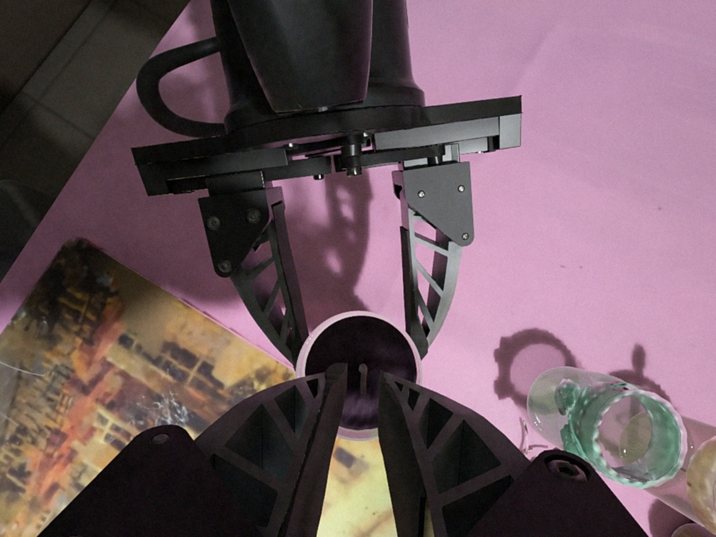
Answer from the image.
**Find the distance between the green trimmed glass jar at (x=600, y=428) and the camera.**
About 10.4 inches

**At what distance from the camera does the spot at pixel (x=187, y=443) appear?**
About 2.3 inches

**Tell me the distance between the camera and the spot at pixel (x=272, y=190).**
About 6.2 inches

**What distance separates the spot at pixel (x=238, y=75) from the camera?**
About 5.1 inches

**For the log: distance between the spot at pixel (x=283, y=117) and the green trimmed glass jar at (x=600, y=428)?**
About 11.0 inches

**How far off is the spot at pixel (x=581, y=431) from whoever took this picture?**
About 8.0 inches

